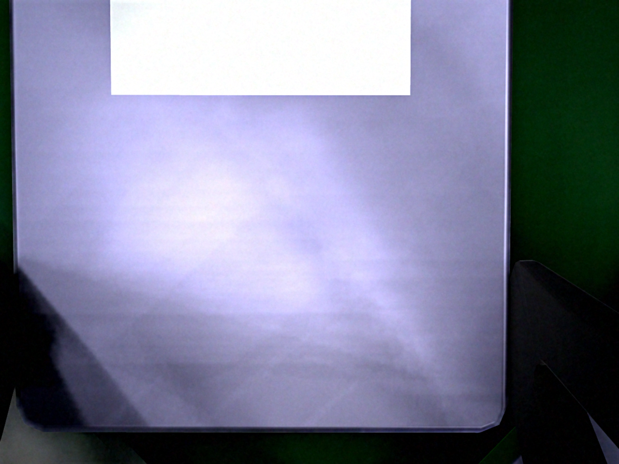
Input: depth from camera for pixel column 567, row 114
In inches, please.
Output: roughly 4.5 inches
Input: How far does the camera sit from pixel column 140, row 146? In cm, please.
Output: roughly 8.6 centimetres
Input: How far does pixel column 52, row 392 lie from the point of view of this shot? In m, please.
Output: roughly 0.088 metres
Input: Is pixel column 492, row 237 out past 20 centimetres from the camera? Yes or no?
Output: no
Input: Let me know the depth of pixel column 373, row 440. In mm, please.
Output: roughly 115 millimetres
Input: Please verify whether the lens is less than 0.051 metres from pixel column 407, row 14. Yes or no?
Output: no
